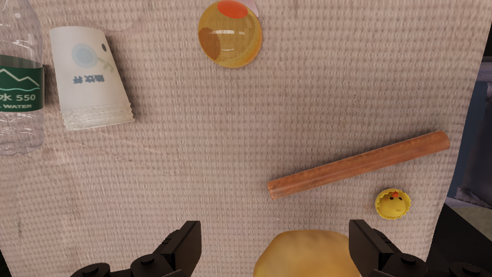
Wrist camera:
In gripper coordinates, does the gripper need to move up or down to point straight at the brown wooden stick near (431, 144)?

up

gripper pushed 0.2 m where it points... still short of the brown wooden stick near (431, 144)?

no

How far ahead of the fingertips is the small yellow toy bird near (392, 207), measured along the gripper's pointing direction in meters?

0.179 m

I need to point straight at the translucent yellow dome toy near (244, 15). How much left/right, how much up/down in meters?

0.028 m left, then 0.170 m up

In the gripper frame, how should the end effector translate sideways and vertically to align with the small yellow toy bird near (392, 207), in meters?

0.162 m right, then 0.050 m down

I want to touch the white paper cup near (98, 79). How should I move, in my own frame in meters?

0.189 m left, then 0.111 m up, then 0.120 m forward

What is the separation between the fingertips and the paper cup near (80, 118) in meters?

0.242 m

